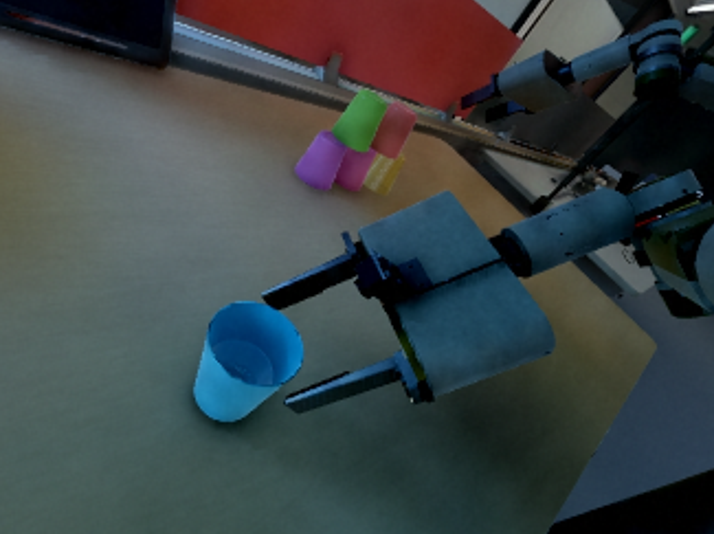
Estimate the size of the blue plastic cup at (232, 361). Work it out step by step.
Actual span ≈ 9.3 cm
Endpoints: (194, 393), (287, 318)
Apparent span = √((287 − 194)² + (393 − 318)²) = 119 px
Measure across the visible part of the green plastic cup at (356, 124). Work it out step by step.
Actual span ≈ 9.5 cm
Endpoints: (347, 145), (373, 92)
Apparent span = √((373 − 347)² + (145 − 92)²) = 59 px
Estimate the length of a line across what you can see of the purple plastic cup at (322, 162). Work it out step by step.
Actual span ≈ 9.1 cm
Endpoints: (307, 184), (339, 140)
Apparent span = √((339 − 307)² + (184 − 140)²) = 54 px
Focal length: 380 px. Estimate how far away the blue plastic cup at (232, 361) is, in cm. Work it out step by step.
Depth = focal length × actual span / apparent span = 380 × 9.3 / 119 = 29.7 cm
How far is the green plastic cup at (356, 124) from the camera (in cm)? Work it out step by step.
Depth = focal length × actual span / apparent span = 380 × 9.5 / 59 = 61.2 cm
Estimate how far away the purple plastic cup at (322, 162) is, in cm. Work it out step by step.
Depth = focal length × actual span / apparent span = 380 × 9.1 / 54 = 64.0 cm
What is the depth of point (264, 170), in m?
0.633
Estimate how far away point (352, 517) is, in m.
0.311
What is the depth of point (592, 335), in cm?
81.8
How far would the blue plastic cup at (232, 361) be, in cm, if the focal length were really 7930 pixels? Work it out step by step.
Depth = focal length × actual span / apparent span = 7930 × 9.3 / 119 = 619.7 cm
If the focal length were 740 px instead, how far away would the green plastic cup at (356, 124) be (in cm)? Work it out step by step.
Depth = focal length × actual span / apparent span = 740 × 9.5 / 59 = 119.2 cm
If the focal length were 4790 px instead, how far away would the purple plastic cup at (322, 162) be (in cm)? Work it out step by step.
Depth = focal length × actual span / apparent span = 4790 × 9.1 / 54 = 807.2 cm
